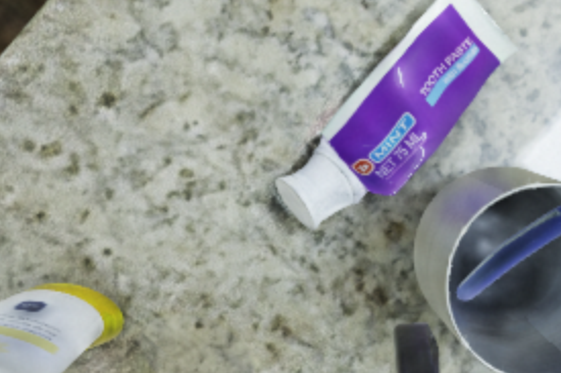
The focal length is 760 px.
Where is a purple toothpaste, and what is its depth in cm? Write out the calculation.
Pixel: (382, 157)
Endpoints: (345, 177), (489, 14)
Span in the image = sqrt((489 - 345)^2 + (177 - 14)^2) = 217 px
True span: about 10.7 cm
Distance from the camera = focal length * true span / span in the image = 760 * 10.7 / 217 = 37.5 cm
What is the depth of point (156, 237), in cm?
39.4
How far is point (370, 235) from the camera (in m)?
0.40
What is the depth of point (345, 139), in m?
0.39
